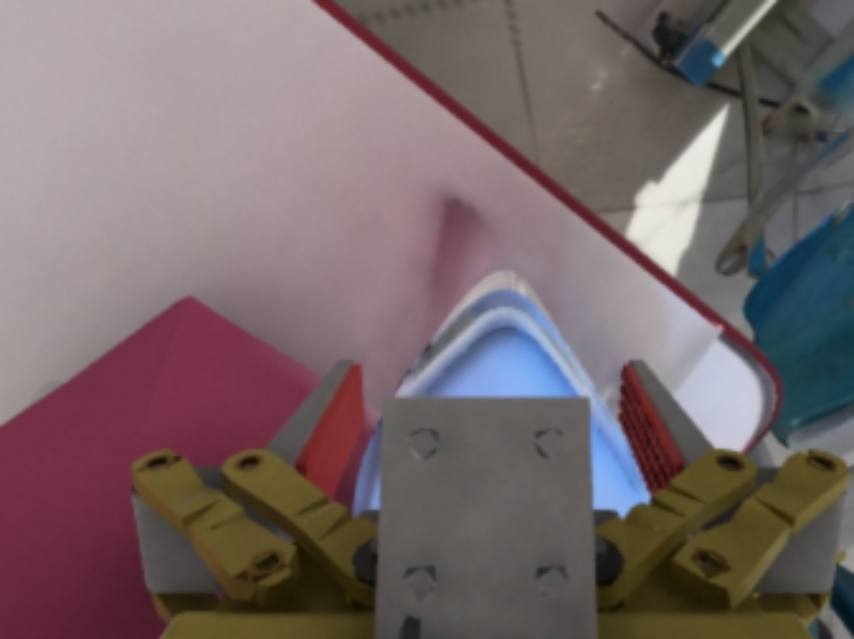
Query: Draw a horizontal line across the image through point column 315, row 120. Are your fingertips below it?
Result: Yes
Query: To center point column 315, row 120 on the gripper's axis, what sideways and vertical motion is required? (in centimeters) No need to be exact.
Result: Left: 8 cm; up: 9 cm
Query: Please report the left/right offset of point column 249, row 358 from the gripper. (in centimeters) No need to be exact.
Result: Left: 11 cm
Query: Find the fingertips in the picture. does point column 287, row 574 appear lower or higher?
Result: Lower
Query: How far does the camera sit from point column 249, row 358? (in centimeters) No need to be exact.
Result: Around 25 cm
